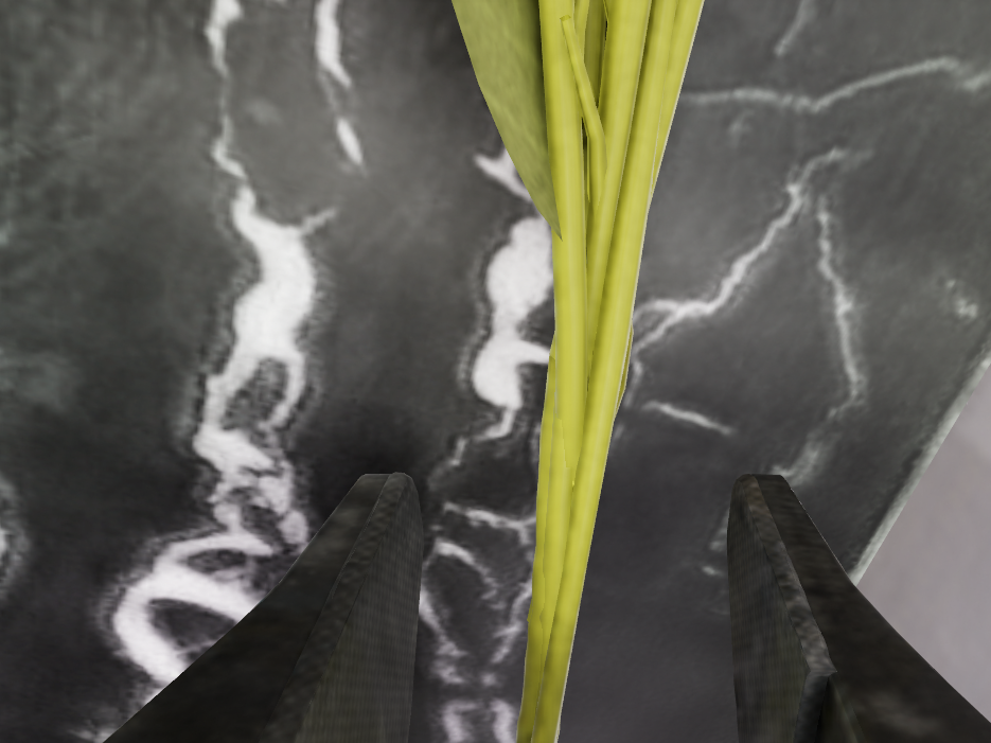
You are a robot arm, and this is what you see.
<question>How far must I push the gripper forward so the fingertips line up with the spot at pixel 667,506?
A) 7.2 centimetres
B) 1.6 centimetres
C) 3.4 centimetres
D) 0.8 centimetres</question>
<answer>C</answer>
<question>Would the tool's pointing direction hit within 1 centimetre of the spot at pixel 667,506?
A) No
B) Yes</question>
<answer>A</answer>
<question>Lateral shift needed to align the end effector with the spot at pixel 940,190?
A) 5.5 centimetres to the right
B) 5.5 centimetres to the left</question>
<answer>A</answer>
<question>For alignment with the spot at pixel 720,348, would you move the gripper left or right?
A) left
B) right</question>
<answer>B</answer>
